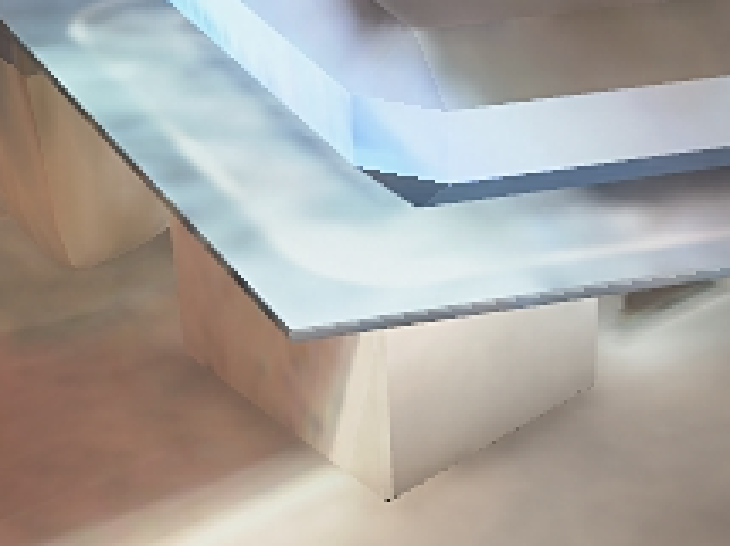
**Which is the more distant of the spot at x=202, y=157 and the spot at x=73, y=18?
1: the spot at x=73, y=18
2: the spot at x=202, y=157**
1: the spot at x=73, y=18

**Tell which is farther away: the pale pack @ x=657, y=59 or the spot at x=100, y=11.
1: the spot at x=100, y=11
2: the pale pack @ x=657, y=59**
1: the spot at x=100, y=11

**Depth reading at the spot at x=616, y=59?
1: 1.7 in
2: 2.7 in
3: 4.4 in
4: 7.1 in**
4: 7.1 in

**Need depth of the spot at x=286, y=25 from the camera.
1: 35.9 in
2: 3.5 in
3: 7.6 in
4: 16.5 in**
3: 7.6 in

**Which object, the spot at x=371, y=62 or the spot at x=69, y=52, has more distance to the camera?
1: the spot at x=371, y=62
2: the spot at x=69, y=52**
2: the spot at x=69, y=52

